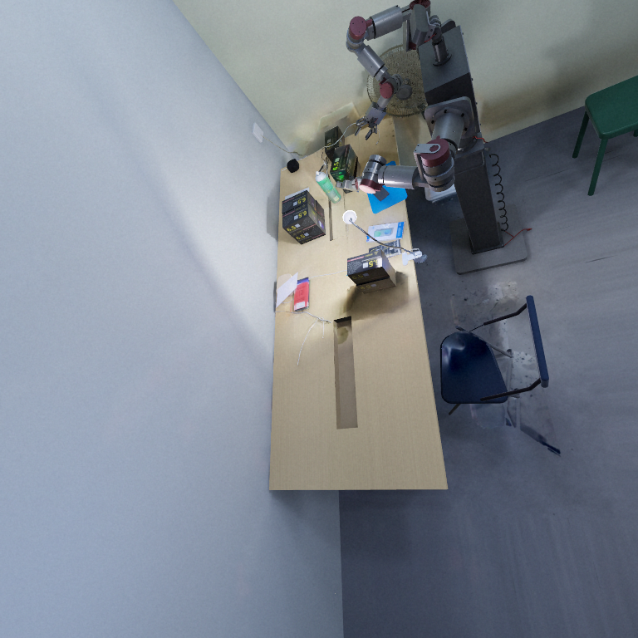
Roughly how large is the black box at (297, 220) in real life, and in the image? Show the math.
True size ≈ 20.9 cm
Edge pixels: (282, 228), (315, 212)
Size in pixels = sqrt((315 - 282)^2 + (228 - 212)^2) = 37 px
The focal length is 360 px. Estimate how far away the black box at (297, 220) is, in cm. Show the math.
Depth = focal length * true size / size in pixels = 360 * 20.9 / 37 = 203.4 cm
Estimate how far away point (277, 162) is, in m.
2.537
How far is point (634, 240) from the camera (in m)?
1.979
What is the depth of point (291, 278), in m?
2.057
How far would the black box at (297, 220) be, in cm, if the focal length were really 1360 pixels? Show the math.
Depth = focal length * true size / size in pixels = 1360 * 20.9 / 37 = 768.2 cm
